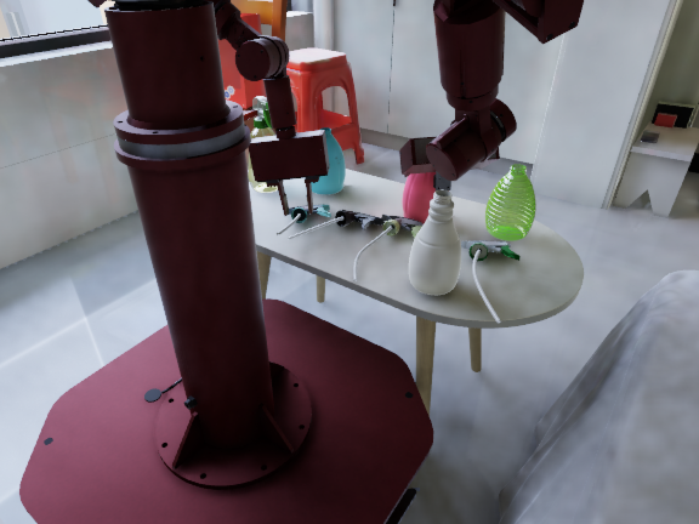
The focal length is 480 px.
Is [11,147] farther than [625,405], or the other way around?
[11,147]

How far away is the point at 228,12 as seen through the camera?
2.475 feet

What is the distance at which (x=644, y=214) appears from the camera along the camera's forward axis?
6.197 feet

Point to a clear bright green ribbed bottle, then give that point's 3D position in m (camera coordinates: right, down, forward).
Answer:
(504, 205), at (0.272, -0.100, 0.876)

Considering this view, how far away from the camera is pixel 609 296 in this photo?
4.773 feet

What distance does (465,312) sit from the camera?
0.738 meters

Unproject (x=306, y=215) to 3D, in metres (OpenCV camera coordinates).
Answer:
(-0.088, -0.093, 0.955)

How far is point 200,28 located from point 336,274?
1.526ft

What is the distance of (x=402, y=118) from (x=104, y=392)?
6.252 feet

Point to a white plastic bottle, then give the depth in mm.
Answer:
[443, 260], 727 mm

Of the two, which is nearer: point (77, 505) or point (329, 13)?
point (77, 505)

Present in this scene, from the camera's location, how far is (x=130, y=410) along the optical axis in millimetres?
775

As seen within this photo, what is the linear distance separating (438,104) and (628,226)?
918mm

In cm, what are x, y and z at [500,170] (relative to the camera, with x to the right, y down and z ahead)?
(66.5, -40.7, 219.4)

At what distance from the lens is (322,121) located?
2.457 m

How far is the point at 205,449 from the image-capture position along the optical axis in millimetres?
707

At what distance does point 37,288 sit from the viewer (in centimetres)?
144.8

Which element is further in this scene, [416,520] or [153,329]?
[153,329]

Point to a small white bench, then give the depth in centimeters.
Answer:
[664,167], 179.3 centimeters

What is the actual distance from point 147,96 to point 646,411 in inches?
25.29
